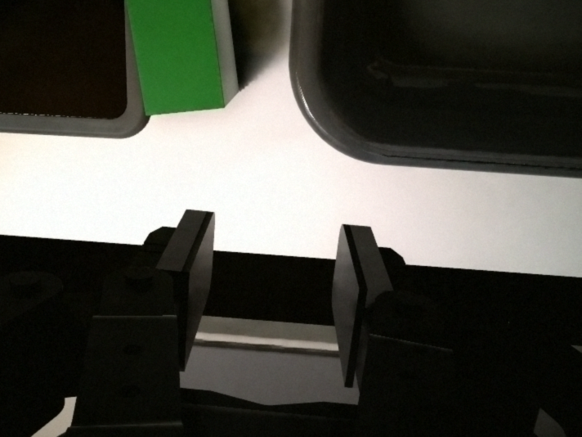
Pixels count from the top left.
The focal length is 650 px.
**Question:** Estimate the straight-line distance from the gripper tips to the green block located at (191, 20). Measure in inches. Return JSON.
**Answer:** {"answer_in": 3.5}

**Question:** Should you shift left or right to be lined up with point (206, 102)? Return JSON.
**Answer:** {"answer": "left"}

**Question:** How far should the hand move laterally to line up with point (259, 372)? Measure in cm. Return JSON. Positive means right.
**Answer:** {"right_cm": -1.5}

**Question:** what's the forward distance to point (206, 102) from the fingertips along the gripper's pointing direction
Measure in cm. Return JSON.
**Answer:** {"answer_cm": 6.5}

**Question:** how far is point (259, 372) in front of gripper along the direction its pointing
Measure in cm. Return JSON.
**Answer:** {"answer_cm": 21.2}

